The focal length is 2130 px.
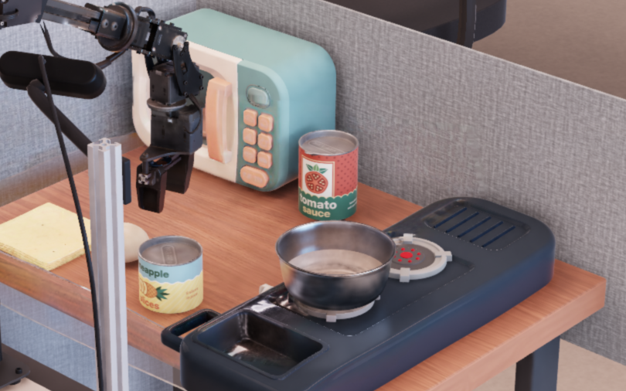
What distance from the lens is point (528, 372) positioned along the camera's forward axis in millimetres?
2260

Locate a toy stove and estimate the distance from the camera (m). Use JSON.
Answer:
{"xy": [451, 239], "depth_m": 2.208}

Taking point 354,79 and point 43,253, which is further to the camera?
point 354,79

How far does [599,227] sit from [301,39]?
42.3cm

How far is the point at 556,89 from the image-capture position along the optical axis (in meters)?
2.202

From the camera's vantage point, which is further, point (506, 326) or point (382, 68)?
point (382, 68)

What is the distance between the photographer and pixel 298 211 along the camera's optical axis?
92.95 inches

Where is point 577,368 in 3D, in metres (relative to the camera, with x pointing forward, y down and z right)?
(3.458, 0.281, 0.430)

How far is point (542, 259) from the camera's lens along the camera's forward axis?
219.0cm

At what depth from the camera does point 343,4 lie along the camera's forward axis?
11.759ft

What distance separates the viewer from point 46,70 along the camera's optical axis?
70.56 inches

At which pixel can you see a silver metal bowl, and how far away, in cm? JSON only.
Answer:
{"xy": [317, 267], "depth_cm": 213.3}

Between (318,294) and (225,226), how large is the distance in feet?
1.007

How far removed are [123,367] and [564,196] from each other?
0.629 m

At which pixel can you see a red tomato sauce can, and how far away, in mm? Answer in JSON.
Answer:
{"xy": [324, 176], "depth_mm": 2315}

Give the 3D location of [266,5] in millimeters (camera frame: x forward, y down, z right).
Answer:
(2448, -219, -54)

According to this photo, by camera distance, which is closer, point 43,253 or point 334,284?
point 334,284

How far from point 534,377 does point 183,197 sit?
17.50 inches

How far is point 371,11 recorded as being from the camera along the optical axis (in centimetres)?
355.7

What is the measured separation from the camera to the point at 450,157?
233.4 cm
